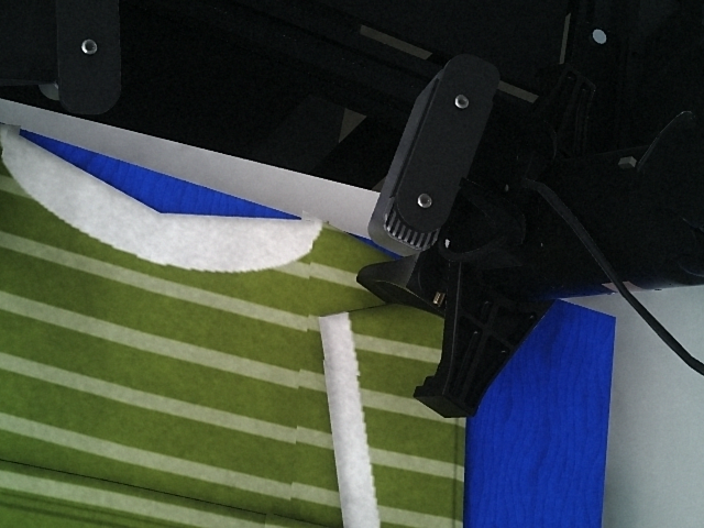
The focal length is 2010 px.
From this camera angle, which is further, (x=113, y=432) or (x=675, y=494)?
(x=675, y=494)

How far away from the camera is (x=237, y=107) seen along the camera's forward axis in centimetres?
143.7

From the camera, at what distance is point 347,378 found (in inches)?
35.38

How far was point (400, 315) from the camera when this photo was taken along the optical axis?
92.3 cm

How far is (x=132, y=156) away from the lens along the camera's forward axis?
3.259 ft

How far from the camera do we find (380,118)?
1115 mm

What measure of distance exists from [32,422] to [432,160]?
203mm

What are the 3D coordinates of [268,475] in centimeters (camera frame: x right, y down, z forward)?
(-3.6, 9.2, 87.1)

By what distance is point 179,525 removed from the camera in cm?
84.0

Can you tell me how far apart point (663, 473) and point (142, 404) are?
13.01 inches

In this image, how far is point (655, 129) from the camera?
1056 millimetres

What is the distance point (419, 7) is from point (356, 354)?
0.914ft

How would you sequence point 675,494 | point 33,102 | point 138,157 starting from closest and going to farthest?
point 138,157 → point 675,494 → point 33,102

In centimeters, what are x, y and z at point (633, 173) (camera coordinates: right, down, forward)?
(10.8, -3.5, 76.8)

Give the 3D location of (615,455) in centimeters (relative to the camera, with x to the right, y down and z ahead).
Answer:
(13.8, 10.1, 105.3)

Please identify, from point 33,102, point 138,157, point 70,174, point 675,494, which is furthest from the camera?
point 33,102

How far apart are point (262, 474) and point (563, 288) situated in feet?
0.521

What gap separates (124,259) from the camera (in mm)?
878

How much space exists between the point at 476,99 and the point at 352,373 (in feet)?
0.546

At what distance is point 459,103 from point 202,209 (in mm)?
170

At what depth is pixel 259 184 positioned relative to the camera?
1.019 m

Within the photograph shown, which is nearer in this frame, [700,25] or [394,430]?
[394,430]

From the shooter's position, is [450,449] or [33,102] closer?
[450,449]
